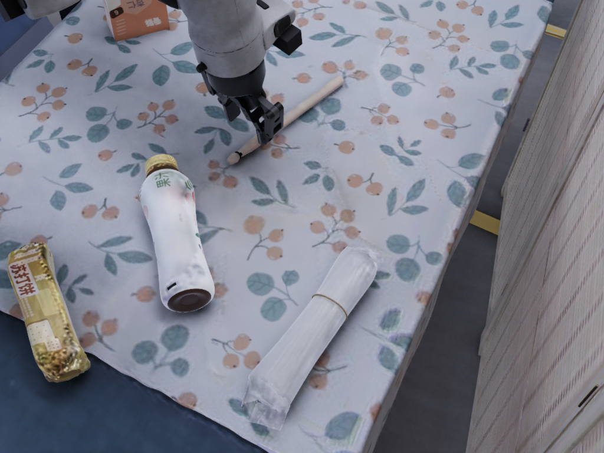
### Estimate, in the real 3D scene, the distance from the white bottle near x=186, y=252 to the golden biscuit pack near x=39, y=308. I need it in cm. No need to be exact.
around 18 cm

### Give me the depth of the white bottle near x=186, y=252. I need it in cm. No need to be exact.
around 90 cm

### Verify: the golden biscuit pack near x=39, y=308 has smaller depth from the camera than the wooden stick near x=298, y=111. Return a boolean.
true

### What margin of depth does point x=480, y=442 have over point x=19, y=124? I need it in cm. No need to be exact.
around 31 cm

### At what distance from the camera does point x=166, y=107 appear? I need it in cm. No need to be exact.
around 112 cm

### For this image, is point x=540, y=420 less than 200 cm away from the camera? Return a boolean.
true

